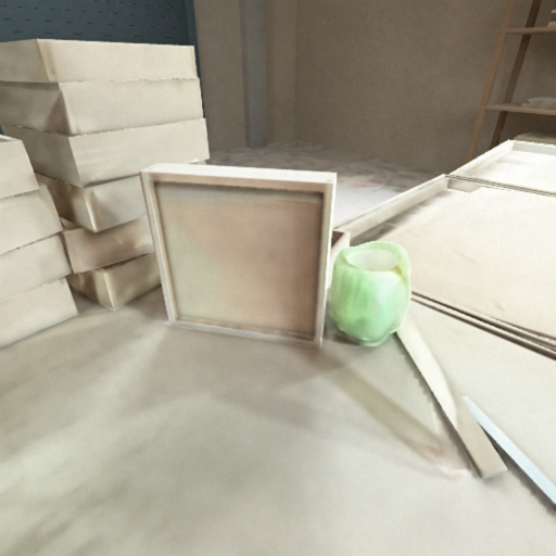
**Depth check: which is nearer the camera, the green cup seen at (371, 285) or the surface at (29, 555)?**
surface at (29, 555)

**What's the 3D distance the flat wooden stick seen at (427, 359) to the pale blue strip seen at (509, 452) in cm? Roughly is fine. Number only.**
12

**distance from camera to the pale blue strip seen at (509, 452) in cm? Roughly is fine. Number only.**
31

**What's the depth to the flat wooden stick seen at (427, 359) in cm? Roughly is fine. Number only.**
41

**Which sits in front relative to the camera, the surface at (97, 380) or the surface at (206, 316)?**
surface at (97, 380)

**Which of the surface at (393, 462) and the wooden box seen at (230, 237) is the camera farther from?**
wooden box seen at (230, 237)

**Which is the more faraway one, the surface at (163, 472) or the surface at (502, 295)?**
surface at (502, 295)

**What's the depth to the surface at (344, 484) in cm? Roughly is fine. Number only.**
30

